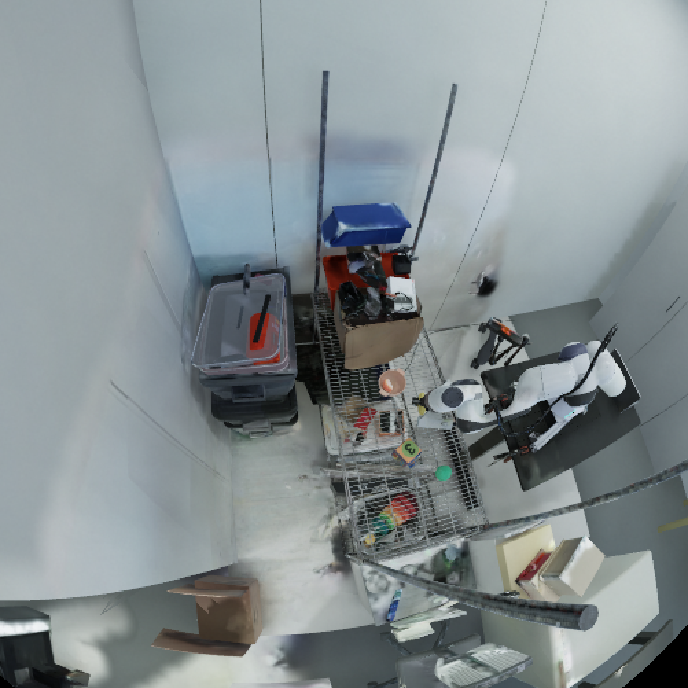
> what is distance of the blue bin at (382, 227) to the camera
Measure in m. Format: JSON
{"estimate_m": 1.32}
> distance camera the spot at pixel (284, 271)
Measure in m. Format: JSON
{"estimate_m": 1.63}
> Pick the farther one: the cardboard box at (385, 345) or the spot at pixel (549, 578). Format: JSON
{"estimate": "cardboard box at (385, 345)"}
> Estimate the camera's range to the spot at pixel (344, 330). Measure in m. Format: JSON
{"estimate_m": 1.43}
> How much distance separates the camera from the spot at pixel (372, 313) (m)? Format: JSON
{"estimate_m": 1.38}
